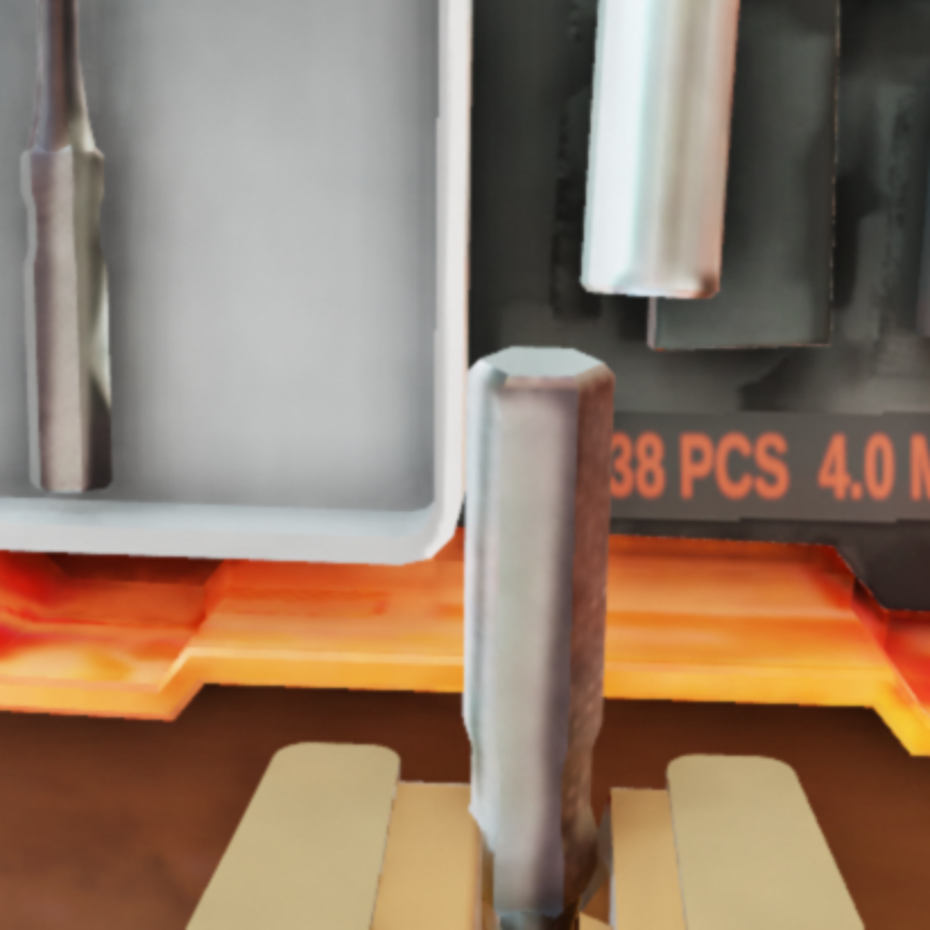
**How far above or below the gripper's pointing line is the silver extension bar in the wrist camera image? (Unit: mm)**
up: 25 millimetres

**The silver extension bar: still ahead of the fingertips after they advance 40 millimetres in the direction they face? True or false?**
false

**how much to nudge the hand left or right for the silver extension bar
(Unit: mm)**
right: 5 millimetres

